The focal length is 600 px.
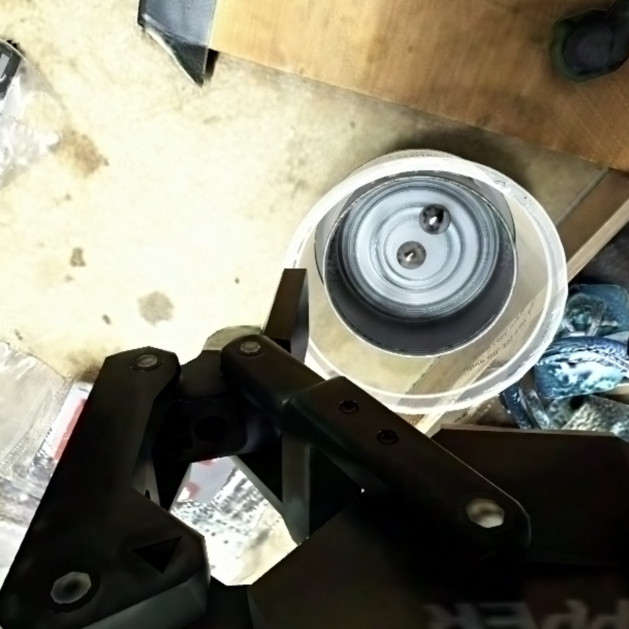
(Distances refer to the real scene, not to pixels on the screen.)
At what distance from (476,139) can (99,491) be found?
241 mm

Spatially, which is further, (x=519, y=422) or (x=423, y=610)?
(x=519, y=422)

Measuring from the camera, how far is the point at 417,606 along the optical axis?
0.072m

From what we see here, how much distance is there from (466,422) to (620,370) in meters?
0.090

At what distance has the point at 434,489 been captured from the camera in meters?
0.078

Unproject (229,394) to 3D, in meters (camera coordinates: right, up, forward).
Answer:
(-0.016, -0.015, 0.115)

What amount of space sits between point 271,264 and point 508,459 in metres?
0.232

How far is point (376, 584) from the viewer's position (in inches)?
2.97

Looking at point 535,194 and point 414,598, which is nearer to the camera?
point 414,598

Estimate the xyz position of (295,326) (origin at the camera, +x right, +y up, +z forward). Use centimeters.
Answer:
(-0.4, -0.3, 13.3)

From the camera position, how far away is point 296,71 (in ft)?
0.816

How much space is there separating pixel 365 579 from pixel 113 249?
27.4 cm

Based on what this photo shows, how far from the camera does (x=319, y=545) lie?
0.081 metres

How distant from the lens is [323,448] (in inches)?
3.62

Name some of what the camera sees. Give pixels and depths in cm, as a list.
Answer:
- round metal container (375, 312): 30.9 cm

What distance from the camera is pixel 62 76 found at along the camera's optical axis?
27.7cm

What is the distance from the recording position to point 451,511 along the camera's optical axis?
2.94 inches

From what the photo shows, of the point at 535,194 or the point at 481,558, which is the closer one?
the point at 481,558
